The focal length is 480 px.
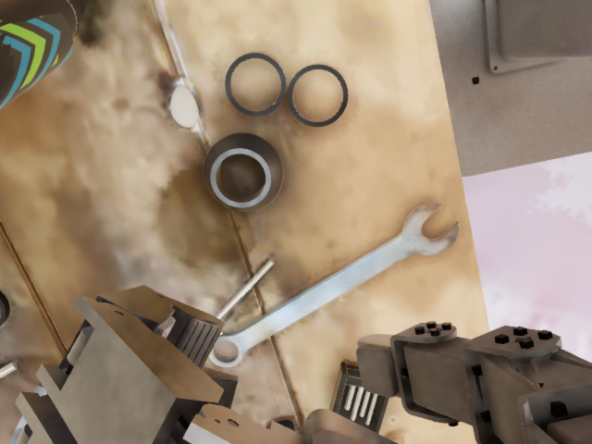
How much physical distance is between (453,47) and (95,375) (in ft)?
2.683

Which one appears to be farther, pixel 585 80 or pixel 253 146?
pixel 585 80

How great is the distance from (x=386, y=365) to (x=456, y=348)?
0.032m

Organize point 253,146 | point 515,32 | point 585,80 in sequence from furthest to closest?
point 585,80 → point 515,32 → point 253,146

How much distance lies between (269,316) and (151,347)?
20.0cm

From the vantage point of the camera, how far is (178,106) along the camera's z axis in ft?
0.913

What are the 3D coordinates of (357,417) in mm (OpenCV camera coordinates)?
(43, 138, 341)

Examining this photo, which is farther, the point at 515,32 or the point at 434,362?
the point at 515,32

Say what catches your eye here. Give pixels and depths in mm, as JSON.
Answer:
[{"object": "black headset cover", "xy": [266, 149], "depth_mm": 282}, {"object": "black spacer ring", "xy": [240, 109], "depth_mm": 278}, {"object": "silver combination wrench", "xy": [327, 291], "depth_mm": 314}]

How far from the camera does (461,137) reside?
0.846 meters

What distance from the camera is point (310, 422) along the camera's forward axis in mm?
115

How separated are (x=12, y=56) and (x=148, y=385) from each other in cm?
13.6

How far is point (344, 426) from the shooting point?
114 millimetres

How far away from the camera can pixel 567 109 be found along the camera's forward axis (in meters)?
0.831

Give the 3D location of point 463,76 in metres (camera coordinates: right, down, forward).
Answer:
(0.283, -0.246, 0.815)

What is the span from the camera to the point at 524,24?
692 mm

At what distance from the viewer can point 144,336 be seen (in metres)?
0.129

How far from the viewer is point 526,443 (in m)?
0.119
